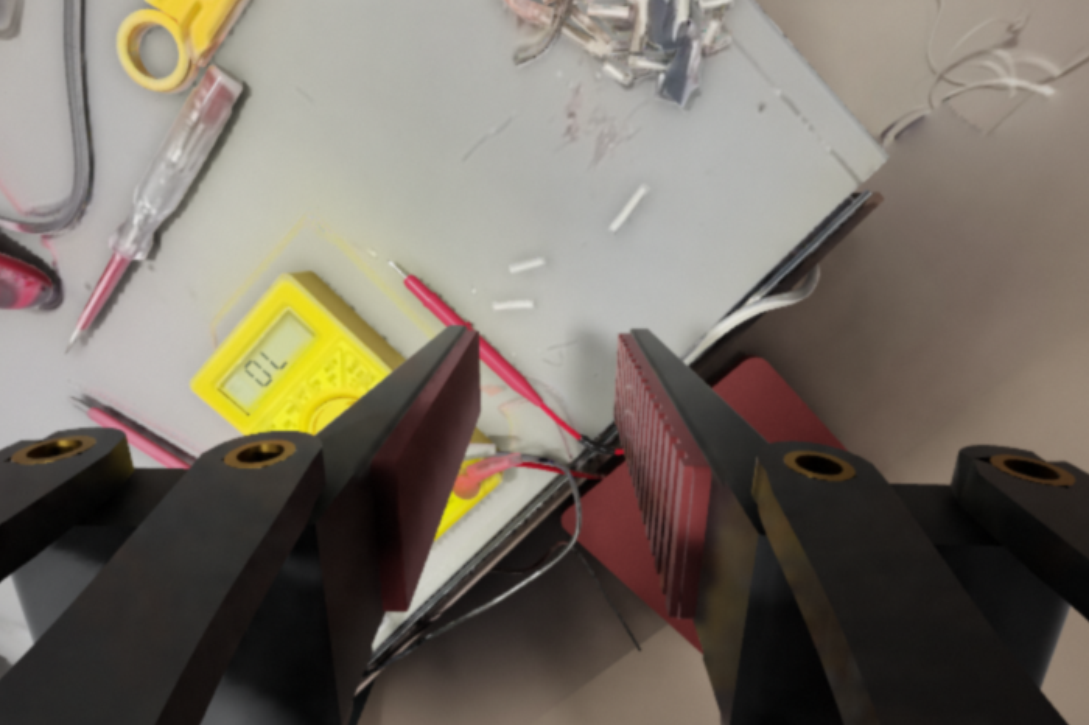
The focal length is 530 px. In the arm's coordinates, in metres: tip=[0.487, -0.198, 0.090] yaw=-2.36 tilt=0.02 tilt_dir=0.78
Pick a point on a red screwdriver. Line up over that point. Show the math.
Red screwdriver: at (131, 433)
Going straight down, the gripper lands at: (555, 300)
Error right in the picture ≈ -0.196 m
Error up in the picture ≈ -0.064 m
Picture right, in the arm's axes = (cos(yaw), sin(yaw)) = (cos(-2.36), sin(-2.36)) = (-0.710, -0.704)
Picture up, in the arm's axes = (-sin(yaw), cos(yaw)) = (0.704, -0.710)
Move = error right × picture right + error up × picture up = -0.196 × (-0.710, -0.704) + (-0.064) × (0.704, -0.710) = (0.094, 0.183) m
Target = tip + move = (0.487, -0.198) + (0.094, 0.183) = (0.581, -0.015) m
Length of the move = √(0.094² + 0.183²) = 0.206 m
Lined up before the move (within 0.02 m)? 0.206 ≥ 0.02, so no
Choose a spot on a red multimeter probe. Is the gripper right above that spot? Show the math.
Red multimeter probe: at (503, 369)
Going straight down, the gripper lands at: (555, 300)
Error right in the picture ≈ -0.022 m
Error up in the picture ≈ -0.030 m
Picture right, in the arm's axes = (cos(yaw), sin(yaw)) = (cos(-2.36), sin(-2.36)) = (-0.710, -0.704)
Picture up, in the arm's axes = (-sin(yaw), cos(yaw)) = (0.704, -0.710)
Move = error right × picture right + error up × picture up = -0.022 × (-0.710, -0.704) + (-0.030) × (0.704, -0.710) = (-0.005, 0.037) m
Target = tip + move = (0.487, -0.198) + (-0.005, 0.037) = (0.482, -0.161) m
Length of the move = √((-0.005)² + 0.037²) = 0.037 m
Lined up (within 0.02 m)? 0.037 ≥ 0.02, so no
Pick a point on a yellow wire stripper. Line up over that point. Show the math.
Yellow wire stripper: at (184, 22)
Going straight down, the gripper lands at: (555, 300)
Error right in the picture ≈ -0.141 m
Error up in the picture ≈ 0.103 m
Picture right, in the arm's axes = (cos(yaw), sin(yaw)) = (cos(-2.36), sin(-2.36)) = (-0.710, -0.704)
Picture up, in the arm's axes = (-sin(yaw), cos(yaw)) = (0.704, -0.710)
Move = error right × picture right + error up × picture up = -0.141 × (-0.710, -0.704) + 0.103 × (0.704, -0.710) = (0.173, 0.026) m
Target = tip + move = (0.487, -0.198) + (0.173, 0.026) = (0.660, -0.172) m
Length of the move = √(0.173² + 0.026²) = 0.175 m
Lined up before the move (within 0.02 m)? 0.175 ≥ 0.02, so no
